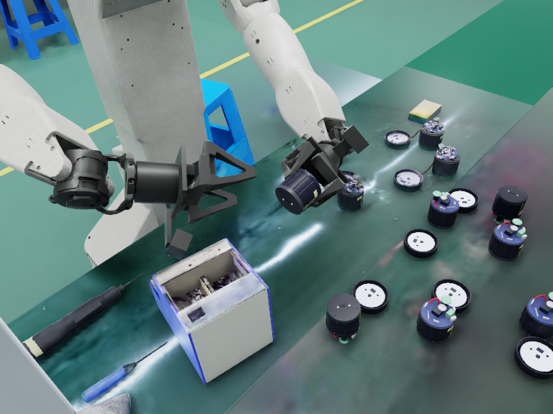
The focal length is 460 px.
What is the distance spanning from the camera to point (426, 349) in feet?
2.534

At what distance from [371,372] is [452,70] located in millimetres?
1108

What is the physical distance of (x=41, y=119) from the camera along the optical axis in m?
0.596

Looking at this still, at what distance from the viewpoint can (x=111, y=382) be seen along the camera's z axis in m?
0.744

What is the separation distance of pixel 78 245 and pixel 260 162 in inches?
46.15

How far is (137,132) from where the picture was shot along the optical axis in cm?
99.9

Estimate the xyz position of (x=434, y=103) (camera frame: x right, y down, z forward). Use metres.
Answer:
(0.444, -0.290, 1.304)

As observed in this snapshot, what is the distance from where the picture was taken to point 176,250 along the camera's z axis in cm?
59.8

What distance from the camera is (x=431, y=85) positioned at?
142.8 cm

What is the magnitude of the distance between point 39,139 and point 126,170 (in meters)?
0.111

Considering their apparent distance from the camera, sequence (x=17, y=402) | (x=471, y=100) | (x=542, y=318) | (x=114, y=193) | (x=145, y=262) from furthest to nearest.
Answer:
(x=114, y=193) → (x=471, y=100) → (x=145, y=262) → (x=542, y=318) → (x=17, y=402)

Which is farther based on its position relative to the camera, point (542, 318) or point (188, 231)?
point (188, 231)

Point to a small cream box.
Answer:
(428, 113)

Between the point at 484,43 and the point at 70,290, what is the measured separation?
1.527 m

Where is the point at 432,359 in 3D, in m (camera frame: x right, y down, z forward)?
(0.255, 0.250, 0.758)

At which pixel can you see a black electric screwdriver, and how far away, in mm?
(53, 330), 800 mm

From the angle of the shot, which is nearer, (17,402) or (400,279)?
(17,402)

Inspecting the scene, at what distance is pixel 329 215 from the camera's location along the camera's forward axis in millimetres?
1023

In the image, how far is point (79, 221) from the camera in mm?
2101
